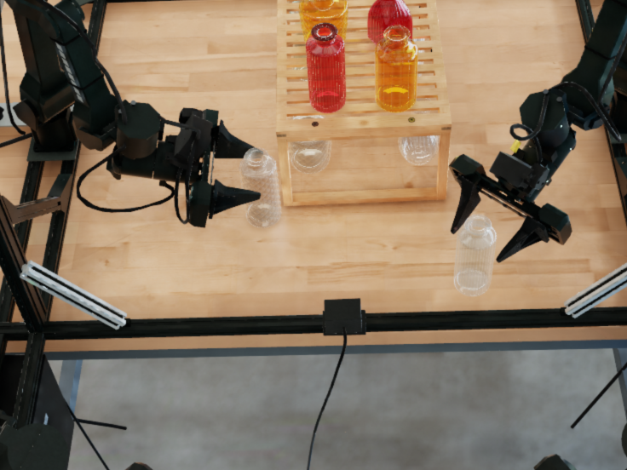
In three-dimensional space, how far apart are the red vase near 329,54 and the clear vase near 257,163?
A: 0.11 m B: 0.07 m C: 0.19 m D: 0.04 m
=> C
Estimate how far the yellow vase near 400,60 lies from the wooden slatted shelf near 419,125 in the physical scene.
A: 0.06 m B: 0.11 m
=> B
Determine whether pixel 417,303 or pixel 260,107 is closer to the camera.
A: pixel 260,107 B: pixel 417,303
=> B
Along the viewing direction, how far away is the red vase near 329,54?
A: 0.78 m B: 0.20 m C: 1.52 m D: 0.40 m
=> C
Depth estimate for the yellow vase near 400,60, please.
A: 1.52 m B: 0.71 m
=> A
